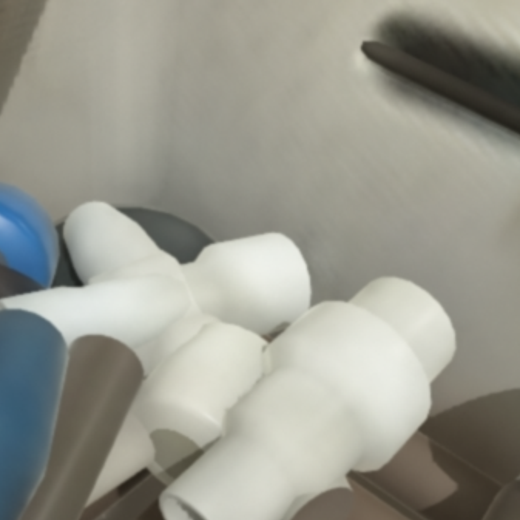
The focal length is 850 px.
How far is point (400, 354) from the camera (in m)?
0.177
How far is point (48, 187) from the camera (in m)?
0.270
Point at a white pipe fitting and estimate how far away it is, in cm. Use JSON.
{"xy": [232, 418], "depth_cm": 17.3}
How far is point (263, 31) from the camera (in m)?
0.236
